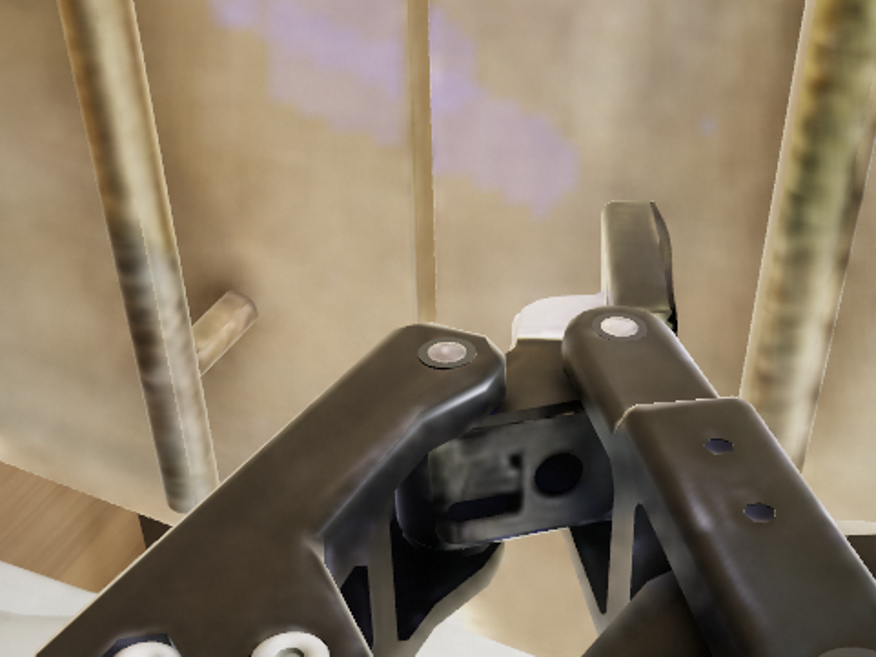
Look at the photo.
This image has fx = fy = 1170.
With 0.2 m more along my pointing direction, would I still be short of the surface at (70, 366)? Answer yes or no. no
Tell me the gap between the fingertips and the surface at (332, 352). Answer in m. Tell me briefly. It measures 0.121 m.
How much further along its pointing direction must the tool tip go to reach the level of the surface at (734, 284) (m)? Tell me briefly. The surface at (734, 284): 0.032 m.
